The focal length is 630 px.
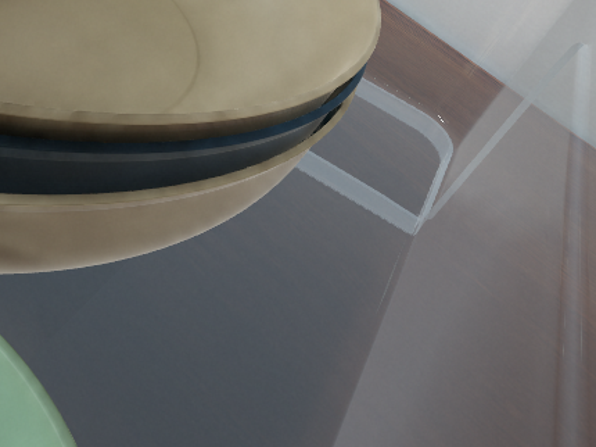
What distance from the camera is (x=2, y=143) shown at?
0.314 feet

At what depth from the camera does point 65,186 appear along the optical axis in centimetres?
11.0

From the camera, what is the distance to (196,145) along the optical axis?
0.372 ft

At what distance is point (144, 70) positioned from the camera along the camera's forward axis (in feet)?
0.613

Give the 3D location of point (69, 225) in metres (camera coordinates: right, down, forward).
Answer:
(-0.042, 0.000, 0.118)

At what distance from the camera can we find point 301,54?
20.3cm

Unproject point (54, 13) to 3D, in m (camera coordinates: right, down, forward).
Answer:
(-0.073, -0.064, 0.187)

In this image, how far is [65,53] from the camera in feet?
0.582

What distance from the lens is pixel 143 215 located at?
12.5cm

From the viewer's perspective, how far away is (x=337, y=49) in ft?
0.607

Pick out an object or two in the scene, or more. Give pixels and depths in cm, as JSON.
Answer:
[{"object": "cream bowl", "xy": [132, 229], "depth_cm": 12.8}]
